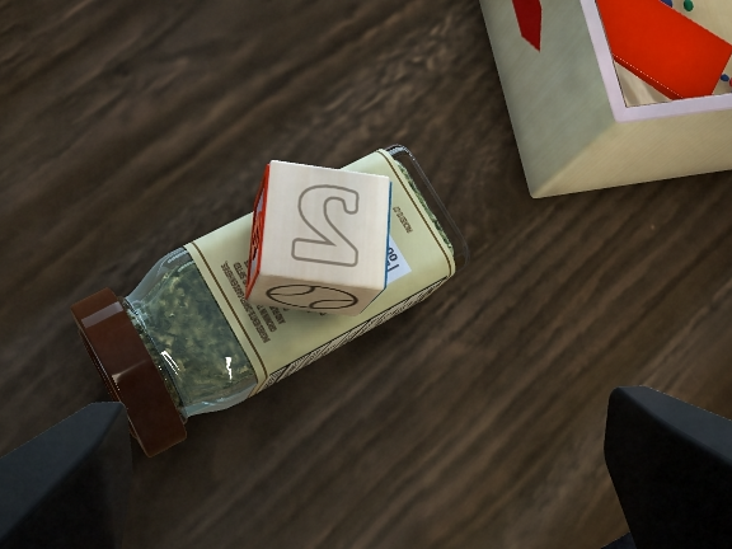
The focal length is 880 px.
the block at column 295, row 233 observed depth - 21 centimeters
pixel column 332, row 78 observed depth - 30 centimeters
pixel column 691, row 311 observed depth - 31 centimeters
pixel column 367, row 219 observed depth - 21 centimeters
pixel column 676, row 5 observed depth - 33 centimeters
pixel column 202, row 525 observed depth - 26 centimeters
